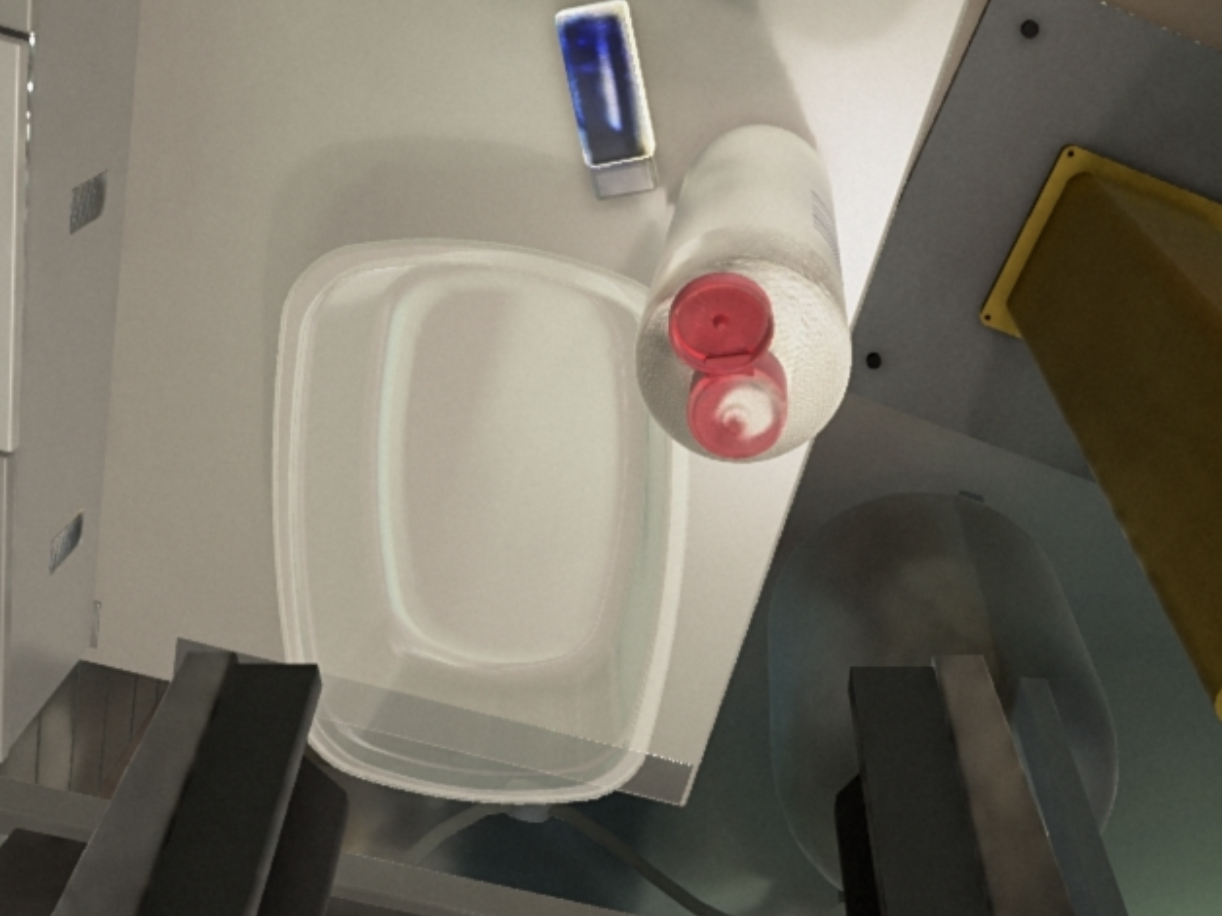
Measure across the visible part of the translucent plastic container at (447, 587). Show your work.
Actual span ≈ 17.3 cm
Edges: (273, 520), (687, 520)
Span in pixels = 687 - 273 = 414 px
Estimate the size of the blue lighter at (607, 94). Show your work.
Actual span ≈ 7.5 cm
Edges: (589, 4), (628, 196)
Span in pixels = sqrt((628 - 589)^2 + (196 - 4)^2) = 196 px
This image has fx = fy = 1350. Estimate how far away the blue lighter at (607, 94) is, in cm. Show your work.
Depth = focal length * actual span / span in pixels = 1350 * 7.5 / 196 = 51.7 cm
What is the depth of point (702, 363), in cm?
34.4
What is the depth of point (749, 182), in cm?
45.0
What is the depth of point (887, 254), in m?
1.39
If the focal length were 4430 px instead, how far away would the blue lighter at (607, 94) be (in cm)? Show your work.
Depth = focal length * actual span / span in pixels = 4430 * 7.5 / 196 = 169.5 cm
